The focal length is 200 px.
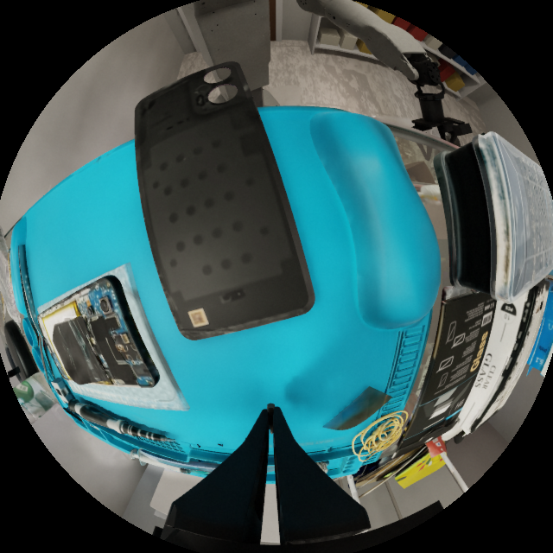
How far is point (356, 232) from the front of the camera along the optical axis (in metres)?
0.09

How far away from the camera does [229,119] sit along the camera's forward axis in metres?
0.08

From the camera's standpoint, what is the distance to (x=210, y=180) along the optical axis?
8.6 centimetres

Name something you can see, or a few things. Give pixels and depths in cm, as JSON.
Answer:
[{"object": "yellow rubber bands", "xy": [371, 438], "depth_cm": 11.0}, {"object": "black phone back panel", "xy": [193, 169], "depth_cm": 8.5}, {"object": "black glass protector box", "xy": [455, 371], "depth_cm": 10.3}, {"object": "plastic organizer box", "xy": [492, 246], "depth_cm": 5.7}]

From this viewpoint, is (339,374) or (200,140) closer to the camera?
(200,140)

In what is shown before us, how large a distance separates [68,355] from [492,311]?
1.191 feet

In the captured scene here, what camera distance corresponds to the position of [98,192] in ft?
0.29

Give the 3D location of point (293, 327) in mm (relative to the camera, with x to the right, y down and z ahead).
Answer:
(9, 26, 101)

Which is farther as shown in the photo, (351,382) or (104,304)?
(351,382)

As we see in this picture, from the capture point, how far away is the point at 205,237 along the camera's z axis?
0.298ft

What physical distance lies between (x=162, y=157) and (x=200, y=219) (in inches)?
1.82

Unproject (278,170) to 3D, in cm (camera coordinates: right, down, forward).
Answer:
(0.1, -5.0, 8.4)

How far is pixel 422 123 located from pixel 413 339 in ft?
1.56

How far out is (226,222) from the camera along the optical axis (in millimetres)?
90

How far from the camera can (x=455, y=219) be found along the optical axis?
0.278 ft

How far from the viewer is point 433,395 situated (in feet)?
0.34

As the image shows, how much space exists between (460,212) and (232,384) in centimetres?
17.7

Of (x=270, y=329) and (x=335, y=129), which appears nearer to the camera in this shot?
(x=335, y=129)
